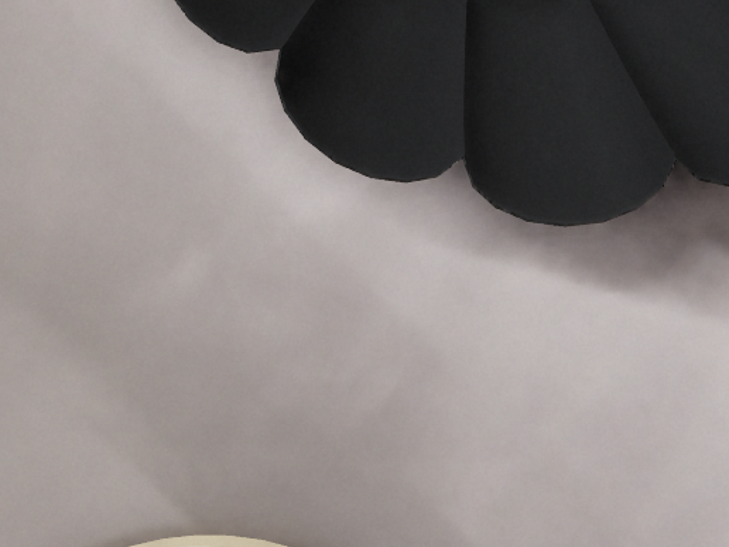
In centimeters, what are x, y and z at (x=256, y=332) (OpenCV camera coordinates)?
(-0.9, 0.5, 13.7)

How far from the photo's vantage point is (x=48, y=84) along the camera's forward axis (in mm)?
130

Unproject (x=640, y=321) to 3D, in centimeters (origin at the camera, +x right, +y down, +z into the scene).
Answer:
(2.3, 0.4, 13.9)

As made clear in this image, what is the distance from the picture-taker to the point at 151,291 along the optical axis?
13.5 centimetres

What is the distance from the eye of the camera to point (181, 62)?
130mm

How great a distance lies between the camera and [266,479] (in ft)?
0.459

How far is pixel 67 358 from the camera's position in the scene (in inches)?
5.34

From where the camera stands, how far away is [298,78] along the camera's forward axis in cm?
11.3

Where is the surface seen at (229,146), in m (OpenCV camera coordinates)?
(-0.011, -0.011, 0.132)

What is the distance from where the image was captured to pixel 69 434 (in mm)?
137

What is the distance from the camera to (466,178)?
0.443ft

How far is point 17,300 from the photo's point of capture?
13.4 cm
